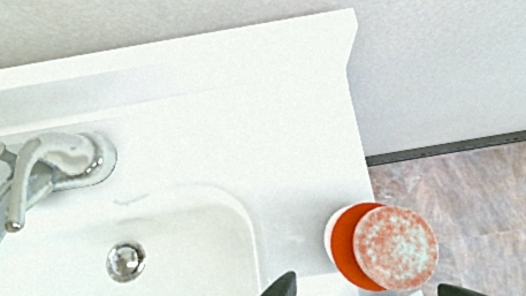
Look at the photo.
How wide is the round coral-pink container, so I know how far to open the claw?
About 51 millimetres across.
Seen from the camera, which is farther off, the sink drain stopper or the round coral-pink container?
The sink drain stopper is the farther one.
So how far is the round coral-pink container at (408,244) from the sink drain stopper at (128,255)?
I get 368 millimetres.
